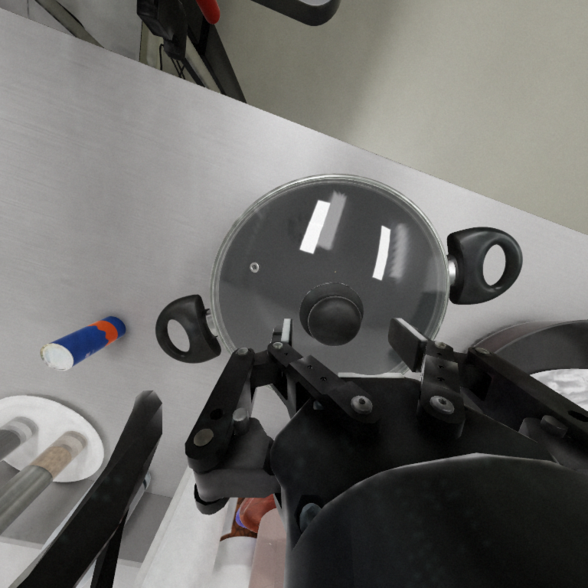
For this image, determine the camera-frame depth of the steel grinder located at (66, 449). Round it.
It's 15 in away.
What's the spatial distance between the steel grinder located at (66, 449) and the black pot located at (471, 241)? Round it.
That's roughly 28 in.
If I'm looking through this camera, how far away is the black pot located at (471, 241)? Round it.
About 8 in.
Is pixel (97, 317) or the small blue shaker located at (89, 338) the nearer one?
The small blue shaker located at (89, 338), by the look of it.
